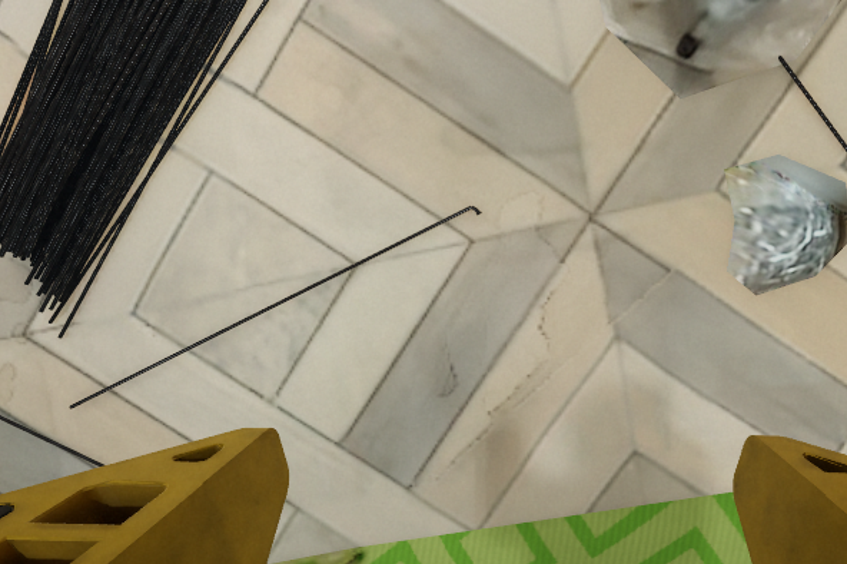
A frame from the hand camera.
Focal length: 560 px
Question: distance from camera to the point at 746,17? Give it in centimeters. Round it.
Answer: 32

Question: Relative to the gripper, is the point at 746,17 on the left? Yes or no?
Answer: no

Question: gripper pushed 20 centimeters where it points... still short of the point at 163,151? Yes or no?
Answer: yes

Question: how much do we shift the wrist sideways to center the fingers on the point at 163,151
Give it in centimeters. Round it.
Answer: left by 22

